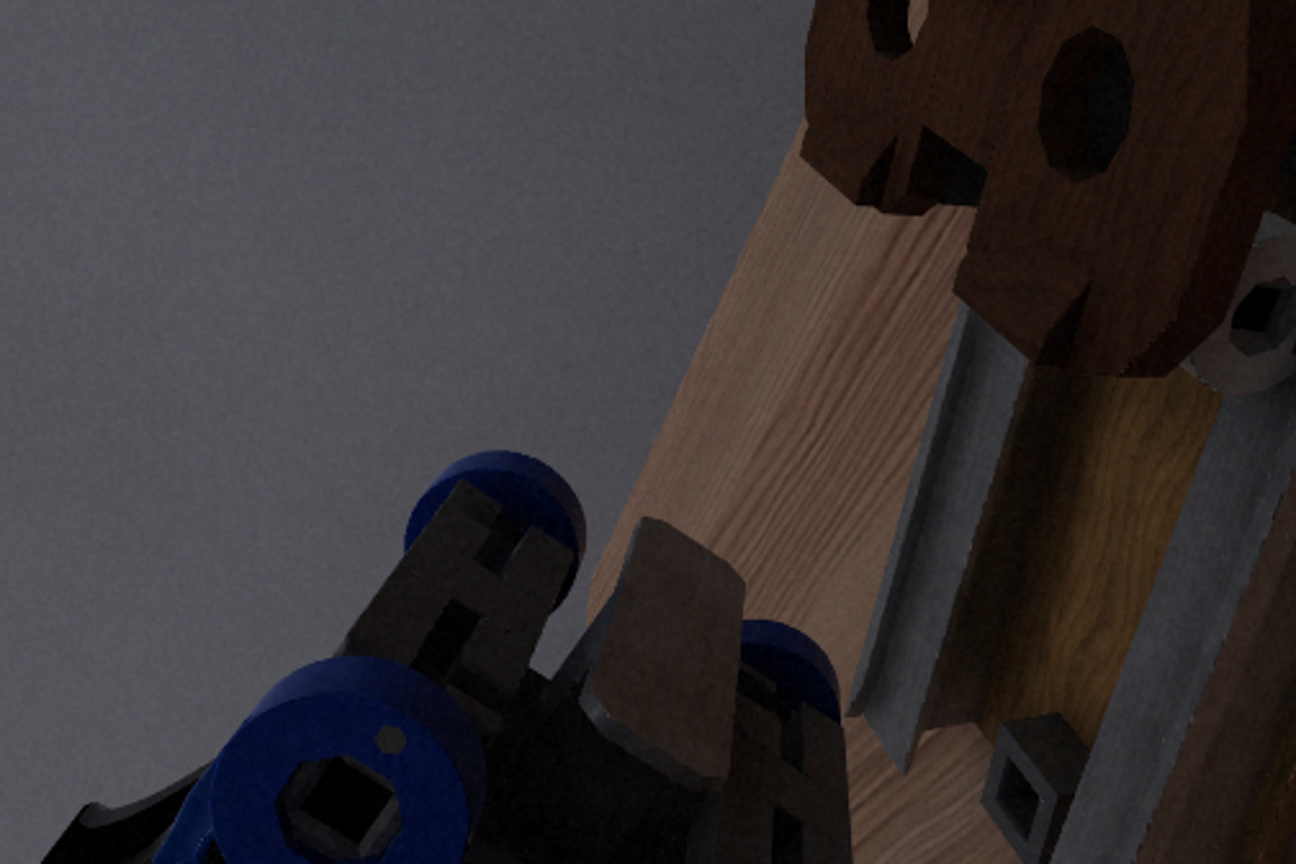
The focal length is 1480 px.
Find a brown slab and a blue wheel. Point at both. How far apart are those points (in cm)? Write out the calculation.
Brown slab: at (1114, 32), depth ~ 24.0 cm
Blue wheel: at (345, 837), depth ~ 18.3 cm
Gap in the image plane ~ 15.7 cm
Depth gap = 24.0 - 18.3 = 5.7 cm
Distance = sqrt(gap in the image plane**2 + depth gap**2) = sqrt(15.7**2 + 5.7**2) = 16.7 cm
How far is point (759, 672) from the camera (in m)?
0.270
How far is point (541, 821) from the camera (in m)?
0.220
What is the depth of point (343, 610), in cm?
127.6
